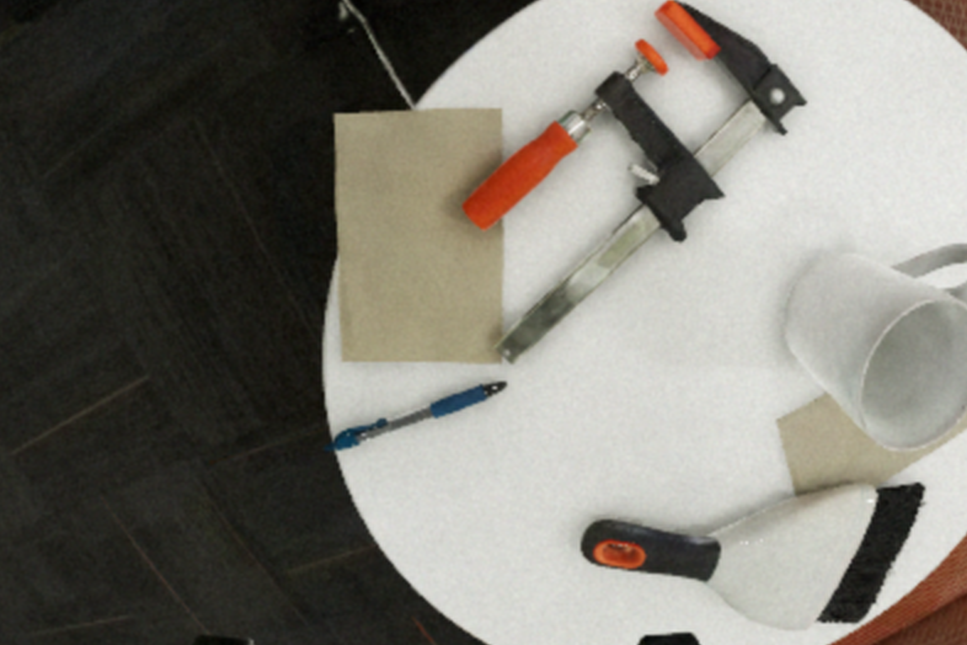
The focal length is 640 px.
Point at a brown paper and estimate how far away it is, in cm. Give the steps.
Position in the image: (431, 163)
Opposite edges: (419, 108), (419, 361)
Span in the image = 361 - 108 = 253 px
Real span ~ 16.6 cm
Distance = focal length * real span / span in the image = 640 * 16.6 / 253 = 42.0 cm
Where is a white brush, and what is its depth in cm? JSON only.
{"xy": [808, 572], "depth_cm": 40.1}
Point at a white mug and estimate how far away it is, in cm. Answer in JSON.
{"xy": [837, 321], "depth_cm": 30.4}
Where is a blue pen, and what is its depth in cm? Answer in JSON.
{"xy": [397, 424], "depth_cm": 43.1}
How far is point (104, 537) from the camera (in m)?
1.467
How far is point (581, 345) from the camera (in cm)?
41.2
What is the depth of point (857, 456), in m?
0.403
